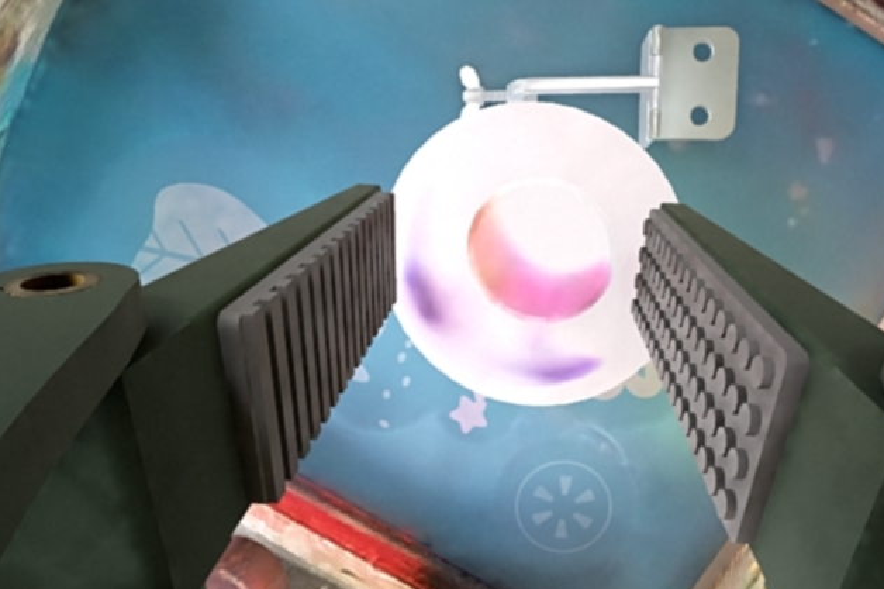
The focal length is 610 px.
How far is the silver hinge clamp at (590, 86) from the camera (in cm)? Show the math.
Actual size ~ 14.4 cm
Edges: (464, 86), (737, 86)
Size in the image = 737 - 464 = 273 px
Distance from the camera = focal length * actual size / size in the image = 610 * 14.4 / 273 = 32.2 cm
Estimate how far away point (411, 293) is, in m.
0.143
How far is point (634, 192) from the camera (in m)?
0.135
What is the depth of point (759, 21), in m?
0.330
